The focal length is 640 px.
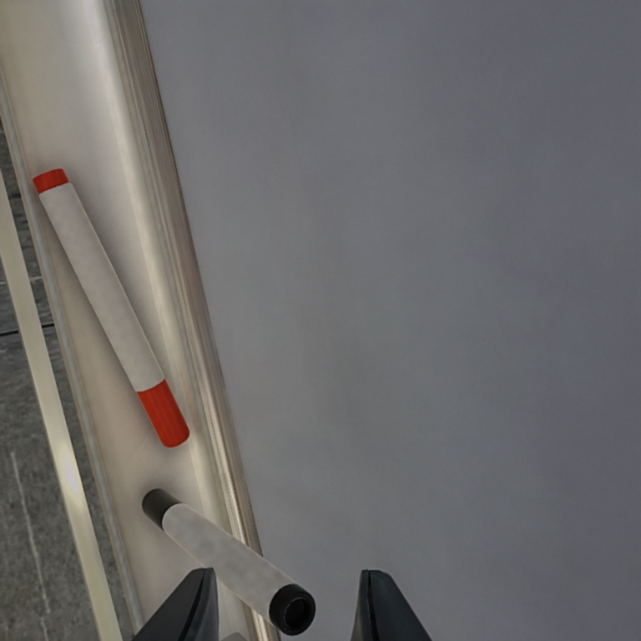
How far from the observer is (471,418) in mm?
120

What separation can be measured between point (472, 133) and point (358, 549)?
0.112m

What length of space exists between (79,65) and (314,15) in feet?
0.378

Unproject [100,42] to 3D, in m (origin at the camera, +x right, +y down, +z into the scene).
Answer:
(-0.074, -0.093, 0.214)

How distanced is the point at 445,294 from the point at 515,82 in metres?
0.039

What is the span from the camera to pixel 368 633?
7.4 centimetres

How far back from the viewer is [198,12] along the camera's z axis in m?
0.170

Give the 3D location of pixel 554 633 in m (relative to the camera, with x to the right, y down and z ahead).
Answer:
(0.043, 0.057, 0.116)

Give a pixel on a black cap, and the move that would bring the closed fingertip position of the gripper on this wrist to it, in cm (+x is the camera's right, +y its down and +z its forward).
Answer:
(155, 509), offset (-4.9, 2.1, 11.9)

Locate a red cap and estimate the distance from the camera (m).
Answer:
(169, 418), 0.218 m

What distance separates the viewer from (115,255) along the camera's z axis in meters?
0.219

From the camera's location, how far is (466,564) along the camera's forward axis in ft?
0.434

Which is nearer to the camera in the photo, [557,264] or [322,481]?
[557,264]

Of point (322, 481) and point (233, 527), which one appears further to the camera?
point (233, 527)

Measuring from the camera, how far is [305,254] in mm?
154

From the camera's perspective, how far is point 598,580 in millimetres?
105

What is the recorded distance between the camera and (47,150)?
0.206 meters

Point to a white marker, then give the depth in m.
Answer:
(98,295), 0.205 m

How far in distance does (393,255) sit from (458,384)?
0.093 feet

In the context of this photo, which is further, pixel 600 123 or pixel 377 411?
pixel 377 411
